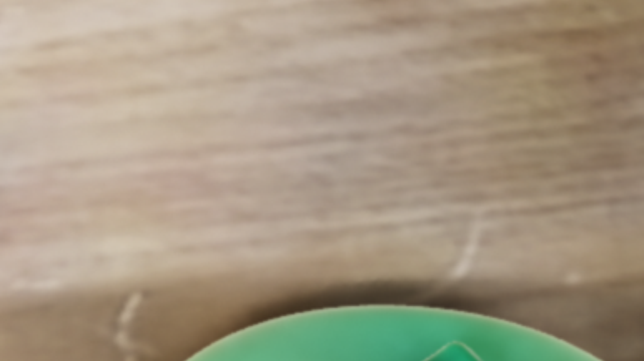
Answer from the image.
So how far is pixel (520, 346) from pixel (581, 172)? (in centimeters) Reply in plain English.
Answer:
The estimated distance from pixel (581, 172) to pixel (520, 346) is 5.7 centimetres.
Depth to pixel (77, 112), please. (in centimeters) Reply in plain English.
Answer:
Pixel (77, 112) appears at a camera distance of 15.1 centimetres.
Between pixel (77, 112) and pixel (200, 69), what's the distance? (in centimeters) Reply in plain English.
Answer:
The 3D distance between pixel (77, 112) and pixel (200, 69) comes to 2.3 centimetres.
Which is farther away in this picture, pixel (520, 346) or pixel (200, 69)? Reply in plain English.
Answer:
As for pixel (520, 346) and pixel (200, 69), the farther away is pixel (200, 69).
